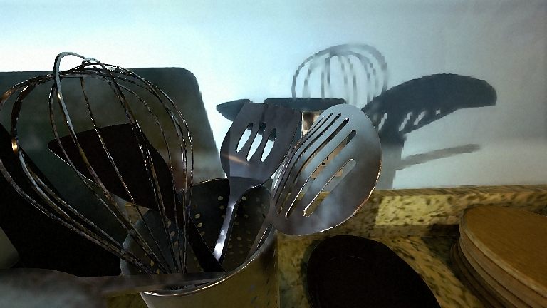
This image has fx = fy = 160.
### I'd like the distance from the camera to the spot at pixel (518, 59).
About 8.4in from the camera.

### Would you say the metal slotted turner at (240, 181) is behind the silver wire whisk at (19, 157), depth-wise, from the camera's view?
Yep.

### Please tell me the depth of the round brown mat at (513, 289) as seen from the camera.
About 7.4in.

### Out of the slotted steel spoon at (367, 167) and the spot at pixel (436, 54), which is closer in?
Should be the slotted steel spoon at (367, 167).

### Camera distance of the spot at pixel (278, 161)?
Around 6.7in.

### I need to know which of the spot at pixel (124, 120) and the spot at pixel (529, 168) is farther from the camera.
That's the spot at pixel (529, 168).

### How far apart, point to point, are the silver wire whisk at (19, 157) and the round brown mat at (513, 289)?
The distance is about 16.8in.

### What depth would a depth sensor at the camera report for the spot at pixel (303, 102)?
Roughly 9.2in.

